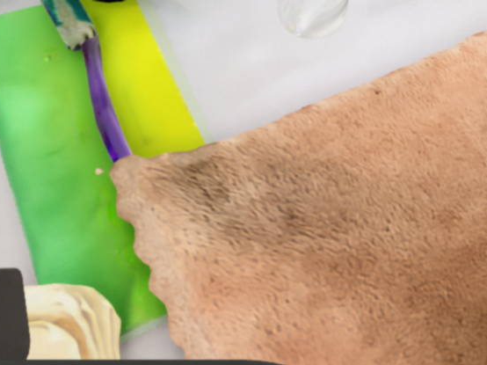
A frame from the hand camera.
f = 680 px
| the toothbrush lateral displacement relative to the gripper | Left 3.7 in. |
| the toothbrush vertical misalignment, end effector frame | Up 1.4 in. |
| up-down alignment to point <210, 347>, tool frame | Down 2.5 in. |
